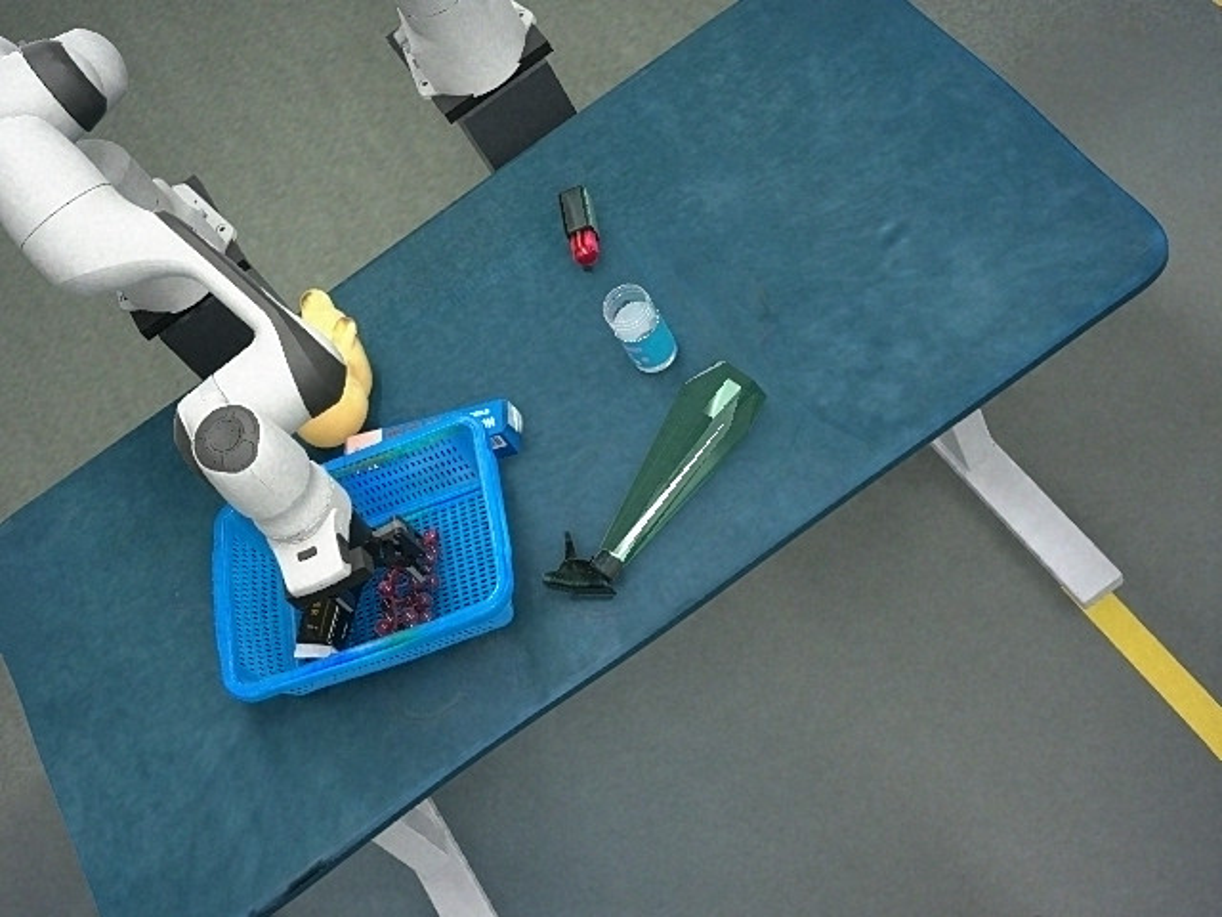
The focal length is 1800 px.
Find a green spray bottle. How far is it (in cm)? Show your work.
Position in the image: (715, 425)
Edge pixels: (626, 565), (738, 369)
Apparent size = sqrt((738 - 626)^2 + (565 - 369)^2) = 226 px
Real size: about 24.6 cm
Depth = focal length * real size / apparent size = 1800 * 24.6 / 226 = 195.9 cm
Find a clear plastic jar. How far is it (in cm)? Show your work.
Position in the image: (631, 308)
Edge pixels: (615, 288), (665, 368)
Apparent size = sqrt((665 - 615)^2 + (368 - 288)^2) = 94 px
Real size: about 11.3 cm
Depth = focal length * real size / apparent size = 1800 * 11.3 / 94 = 216.4 cm
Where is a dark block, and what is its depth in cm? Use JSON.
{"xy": [583, 251], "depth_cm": 218.5}
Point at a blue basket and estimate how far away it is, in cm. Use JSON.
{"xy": [478, 436], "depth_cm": 200.9}
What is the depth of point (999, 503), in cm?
263.7
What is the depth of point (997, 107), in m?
2.11
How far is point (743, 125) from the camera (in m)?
2.24
